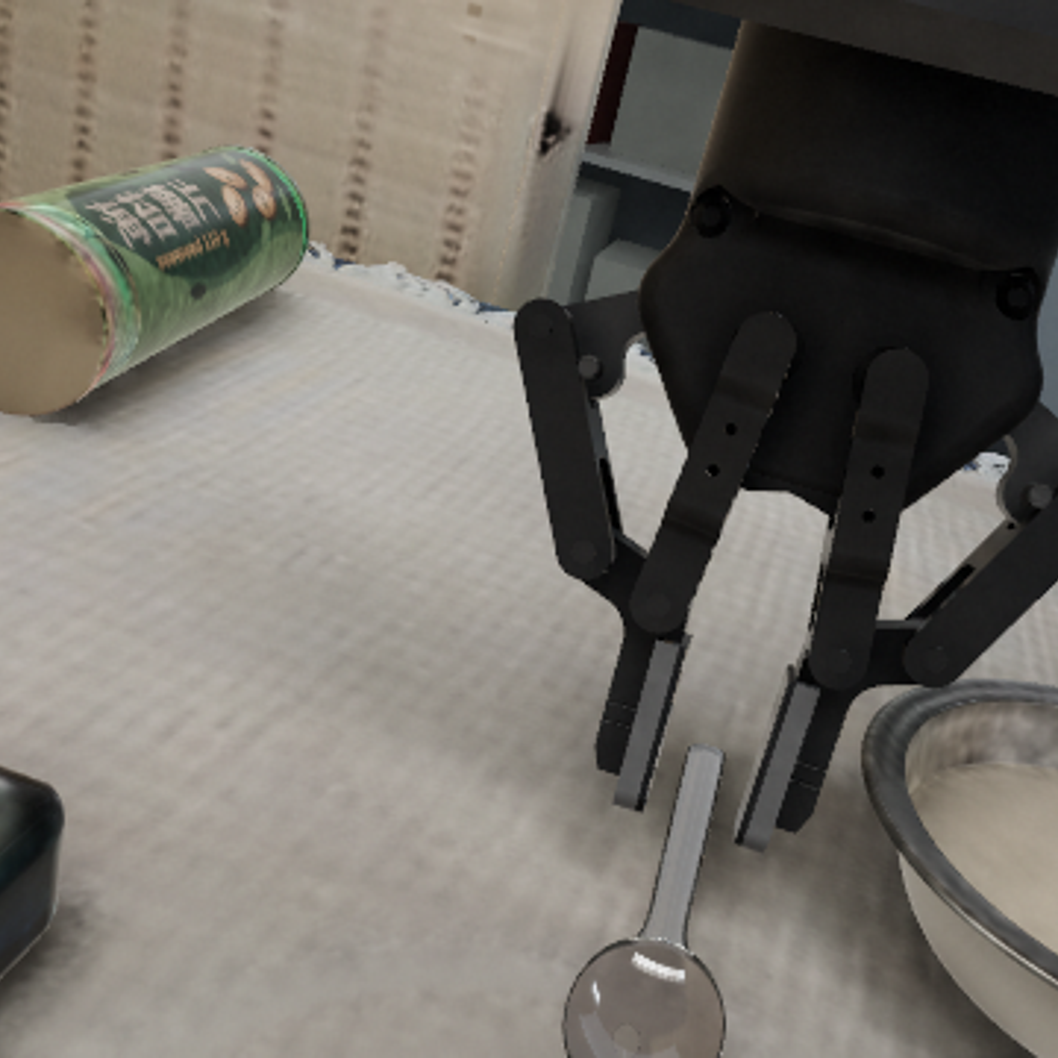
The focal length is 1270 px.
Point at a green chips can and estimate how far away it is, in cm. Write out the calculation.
Location: (157, 218)
Endpoints: (137, 168), (213, 319)
Size in pixels = sqrt((213 - 137)^2 + (319 - 168)^2) = 169 px
Real size ≈ 6.3 cm
Distance = focal length * real size / size in pixels = 1270 * 6.3 / 169 = 47.3 cm
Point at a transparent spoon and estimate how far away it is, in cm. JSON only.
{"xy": [624, 1003], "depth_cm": 24.8}
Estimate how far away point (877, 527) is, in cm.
25.1
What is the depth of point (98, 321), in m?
0.411
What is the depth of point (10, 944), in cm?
21.3
